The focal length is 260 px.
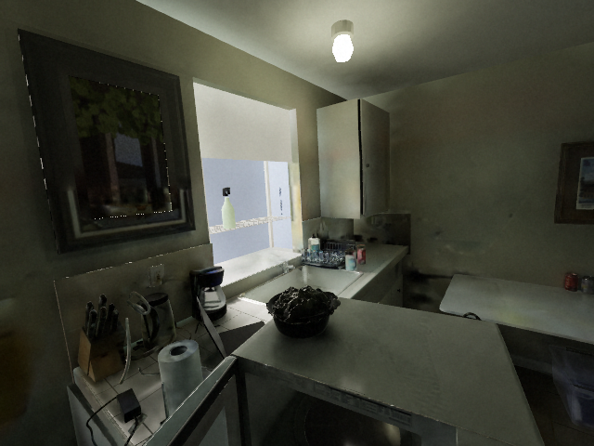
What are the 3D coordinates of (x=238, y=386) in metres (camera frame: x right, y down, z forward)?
(-0.126, 0.351, 0.568)

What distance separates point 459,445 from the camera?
354 millimetres

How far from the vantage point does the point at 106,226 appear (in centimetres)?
108.0

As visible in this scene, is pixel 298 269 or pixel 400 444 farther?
pixel 298 269

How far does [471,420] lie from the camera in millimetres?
388

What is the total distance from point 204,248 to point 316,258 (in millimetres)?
869

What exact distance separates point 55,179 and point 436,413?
1.29m

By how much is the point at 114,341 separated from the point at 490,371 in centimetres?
113.8

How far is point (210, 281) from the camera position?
131.5cm

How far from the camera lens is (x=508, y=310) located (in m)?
1.70

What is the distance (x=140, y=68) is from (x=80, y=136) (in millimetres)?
401

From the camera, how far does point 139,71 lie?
1150 millimetres

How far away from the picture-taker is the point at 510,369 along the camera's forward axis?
485 mm

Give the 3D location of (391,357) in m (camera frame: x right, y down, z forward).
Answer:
(0.190, 0.271, 0.535)

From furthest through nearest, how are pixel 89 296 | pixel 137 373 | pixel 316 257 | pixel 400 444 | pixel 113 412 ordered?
1. pixel 316 257
2. pixel 89 296
3. pixel 137 373
4. pixel 113 412
5. pixel 400 444

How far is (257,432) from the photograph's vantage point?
2.029 feet

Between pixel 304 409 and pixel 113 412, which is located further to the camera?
pixel 113 412
